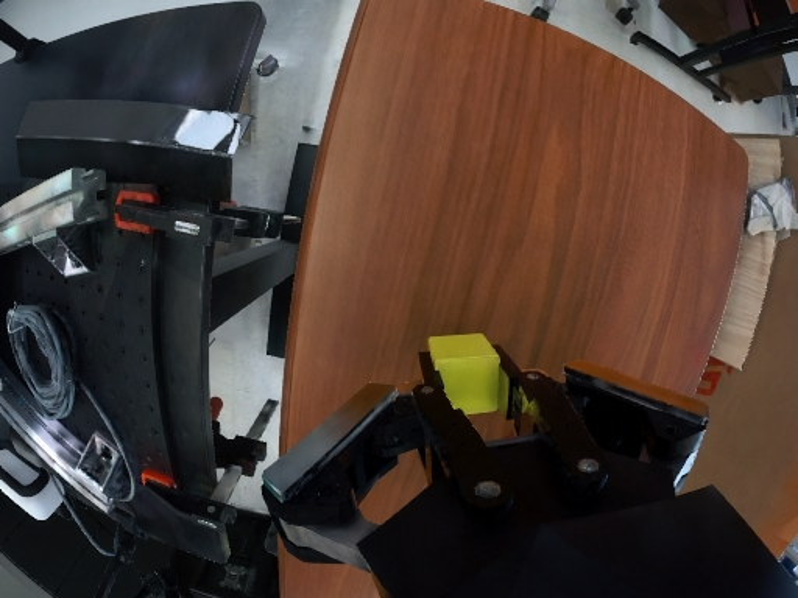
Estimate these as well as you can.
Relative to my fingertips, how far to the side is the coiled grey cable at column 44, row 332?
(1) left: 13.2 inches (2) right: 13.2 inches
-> 1
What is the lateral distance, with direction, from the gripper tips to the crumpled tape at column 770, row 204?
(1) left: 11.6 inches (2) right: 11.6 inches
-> 2
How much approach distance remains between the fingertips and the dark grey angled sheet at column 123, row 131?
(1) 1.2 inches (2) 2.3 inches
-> 2
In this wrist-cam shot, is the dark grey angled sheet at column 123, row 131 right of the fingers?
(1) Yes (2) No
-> 2
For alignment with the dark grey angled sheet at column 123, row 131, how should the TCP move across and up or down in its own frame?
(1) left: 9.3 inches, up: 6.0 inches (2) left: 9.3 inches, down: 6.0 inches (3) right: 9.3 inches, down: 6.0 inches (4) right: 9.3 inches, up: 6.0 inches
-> 1
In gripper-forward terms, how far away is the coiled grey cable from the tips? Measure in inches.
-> 1.0 inches
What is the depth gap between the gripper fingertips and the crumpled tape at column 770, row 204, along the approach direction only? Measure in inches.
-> 0.6 inches
